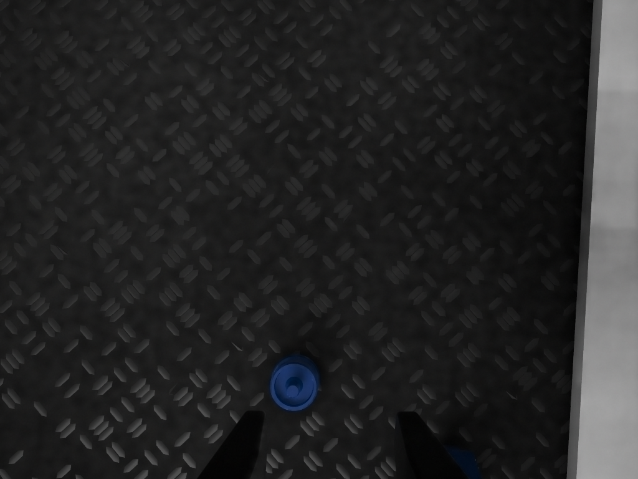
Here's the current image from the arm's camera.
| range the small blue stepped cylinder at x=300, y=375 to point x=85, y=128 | 10 centimetres |
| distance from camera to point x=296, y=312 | 17 centimetres |
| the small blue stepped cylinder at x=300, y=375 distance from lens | 16 centimetres |
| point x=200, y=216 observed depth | 18 centimetres |
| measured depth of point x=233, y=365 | 17 centimetres |
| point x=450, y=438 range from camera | 17 centimetres |
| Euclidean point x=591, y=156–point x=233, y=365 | 13 centimetres |
